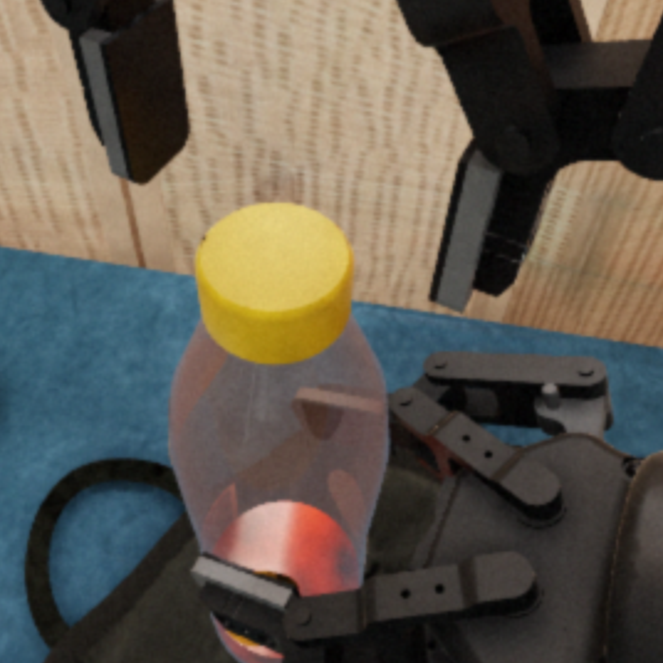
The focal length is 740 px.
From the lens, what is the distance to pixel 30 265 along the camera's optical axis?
65.1 cm

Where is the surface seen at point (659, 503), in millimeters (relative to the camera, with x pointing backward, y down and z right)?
(-178, 37, 74)

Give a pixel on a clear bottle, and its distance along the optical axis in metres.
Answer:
(298, 350), 0.163 metres

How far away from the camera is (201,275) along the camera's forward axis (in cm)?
15.9

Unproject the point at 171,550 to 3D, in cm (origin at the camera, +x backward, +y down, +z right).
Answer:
(-46.9, 13.3, -10.1)

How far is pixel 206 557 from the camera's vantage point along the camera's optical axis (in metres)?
0.237

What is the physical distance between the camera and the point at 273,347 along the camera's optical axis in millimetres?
161

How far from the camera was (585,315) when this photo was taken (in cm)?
94.8

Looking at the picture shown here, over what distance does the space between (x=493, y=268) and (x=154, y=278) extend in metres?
0.549

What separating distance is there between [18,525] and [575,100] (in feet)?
1.651

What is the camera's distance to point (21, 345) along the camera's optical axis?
1.962ft

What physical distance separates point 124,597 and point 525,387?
313 mm

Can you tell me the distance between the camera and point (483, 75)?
0.101 m

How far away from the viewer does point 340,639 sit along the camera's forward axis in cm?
20.7
